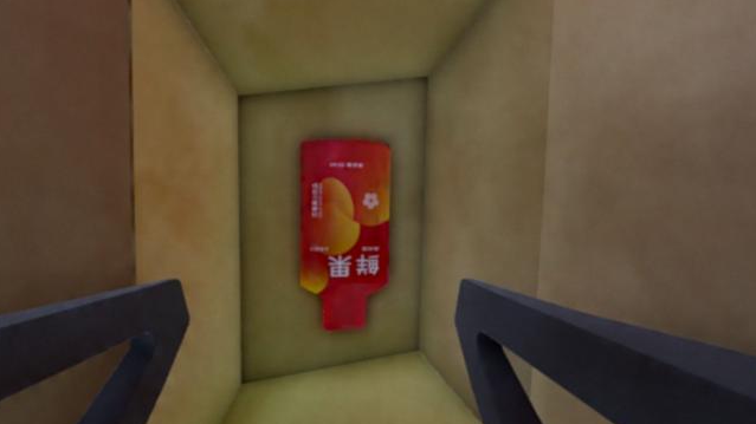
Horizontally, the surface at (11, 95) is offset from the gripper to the left.
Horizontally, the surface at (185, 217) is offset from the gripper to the left.
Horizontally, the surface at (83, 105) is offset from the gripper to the left.
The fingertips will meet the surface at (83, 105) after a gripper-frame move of 7.2 cm left, 4.8 cm up and 3.0 cm forward.
